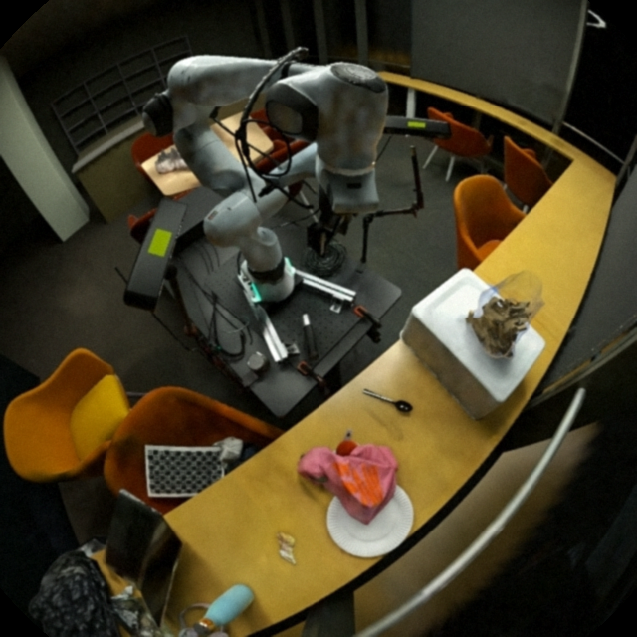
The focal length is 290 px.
Depth-wise, which is further back, the light blue water bottle @ x=223, y=609 or the laptop @ x=140, y=560? -> The laptop.
Let me check the distance from point x=554, y=449 to the chair @ x=58, y=410. (Unit: centimetres) A rough figure will do. -> 211 centimeters.
Tell me the distance from the viewpoint to the chair @ x=58, y=410. (Unit: centimetres) A rough figure will do. -> 107 centimeters.
How much more remote from the camera is the calibration board @ x=170, y=464 than point x=439, y=477? (Unit: centimetres) A rough figure will do. -> 20 centimeters.
